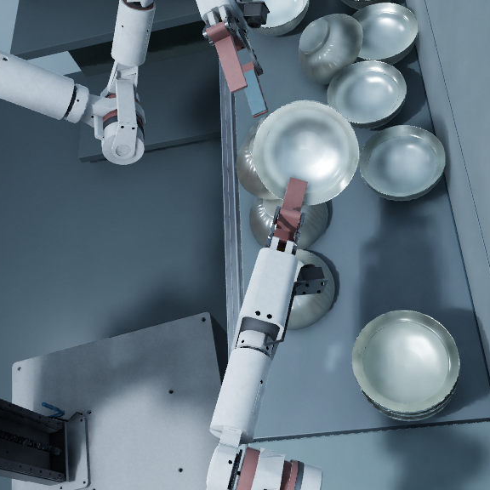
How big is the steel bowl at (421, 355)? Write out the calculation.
Actual span ~ 11.6 cm
Edge pixels: (352, 361), (459, 361)
Span in the image = 459 - 352 = 107 px
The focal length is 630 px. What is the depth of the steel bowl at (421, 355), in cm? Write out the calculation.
Distance = focal length * actual span / span in the image = 630 * 11.6 / 107 = 68.3 cm
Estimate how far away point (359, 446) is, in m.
0.768
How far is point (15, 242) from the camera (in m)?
2.390
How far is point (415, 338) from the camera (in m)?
0.735
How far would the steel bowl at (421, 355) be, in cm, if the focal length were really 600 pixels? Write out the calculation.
Distance = focal length * actual span / span in the image = 600 * 11.6 / 107 = 65.0 cm
